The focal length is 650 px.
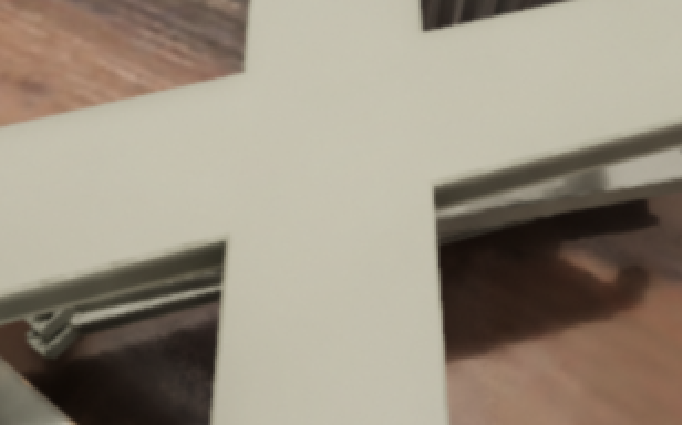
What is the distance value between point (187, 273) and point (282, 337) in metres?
0.023

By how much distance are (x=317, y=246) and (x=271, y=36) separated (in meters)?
0.044

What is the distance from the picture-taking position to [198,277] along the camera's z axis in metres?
0.184

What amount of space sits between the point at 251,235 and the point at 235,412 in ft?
0.088

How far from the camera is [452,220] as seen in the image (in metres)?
0.185

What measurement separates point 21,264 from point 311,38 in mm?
62

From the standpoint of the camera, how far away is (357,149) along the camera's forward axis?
10.7cm

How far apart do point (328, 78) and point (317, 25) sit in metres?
0.013

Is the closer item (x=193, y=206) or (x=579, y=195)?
(x=193, y=206)

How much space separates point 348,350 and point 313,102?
4.4cm

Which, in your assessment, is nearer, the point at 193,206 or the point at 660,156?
the point at 193,206

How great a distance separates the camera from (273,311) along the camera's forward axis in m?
0.091

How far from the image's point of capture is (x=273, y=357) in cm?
8.8

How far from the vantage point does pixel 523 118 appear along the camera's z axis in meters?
0.110

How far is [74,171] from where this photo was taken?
0.104m

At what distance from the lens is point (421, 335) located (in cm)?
9.0

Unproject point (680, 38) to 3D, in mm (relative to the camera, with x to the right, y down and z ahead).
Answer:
(60, -30, 120)

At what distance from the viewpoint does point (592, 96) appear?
0.113 meters

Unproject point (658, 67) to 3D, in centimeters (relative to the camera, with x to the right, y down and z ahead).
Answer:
(5.5, -2.5, 11.6)

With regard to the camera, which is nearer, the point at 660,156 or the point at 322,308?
the point at 322,308

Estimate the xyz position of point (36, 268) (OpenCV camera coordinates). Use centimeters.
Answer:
(-4.5, 0.8, 9.5)
